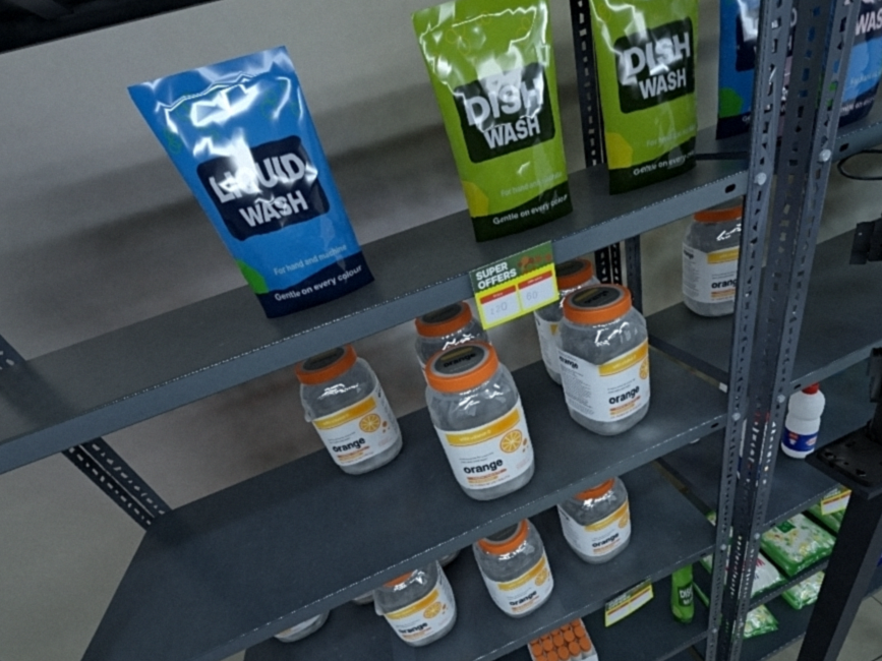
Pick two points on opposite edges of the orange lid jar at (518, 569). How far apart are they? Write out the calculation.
True size ≈ 14.3 cm
Edge pixels: (486, 585), (547, 557)
Apparent size = √((547 − 486)² + (585 − 557)²) = 67 px
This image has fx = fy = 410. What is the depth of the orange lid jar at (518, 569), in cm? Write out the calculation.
Depth = focal length × true size / apparent size = 410 × 14.3 / 67 = 87.5 cm
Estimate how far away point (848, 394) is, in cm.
114.9
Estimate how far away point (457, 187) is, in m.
1.109
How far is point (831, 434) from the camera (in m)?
1.053
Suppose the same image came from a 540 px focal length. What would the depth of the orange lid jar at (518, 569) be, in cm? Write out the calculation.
Depth = focal length × true size / apparent size = 540 × 14.3 / 67 = 115.3 cm
